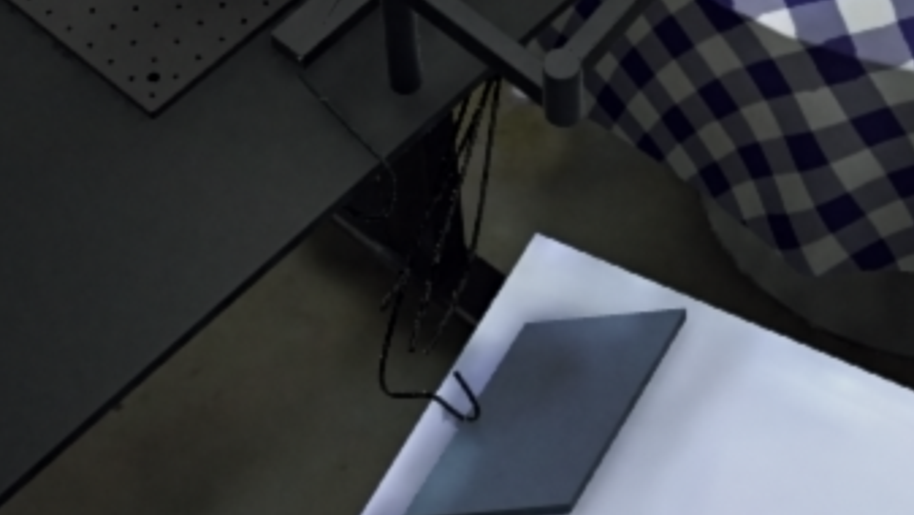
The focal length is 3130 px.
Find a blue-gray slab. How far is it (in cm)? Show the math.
Position in the image: (532, 432)
Edge pixels: (485, 383), (603, 457)
Span in the image = sqrt((603 - 485)**2 + (457 - 383)**2) = 139 px
Physical span ~ 11.2 cm
Distance = focal length * physical span / span in the image = 3130 * 11.2 / 139 = 252.2 cm
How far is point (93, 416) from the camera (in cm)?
233.5
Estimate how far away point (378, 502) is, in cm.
241.9
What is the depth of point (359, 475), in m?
3.284
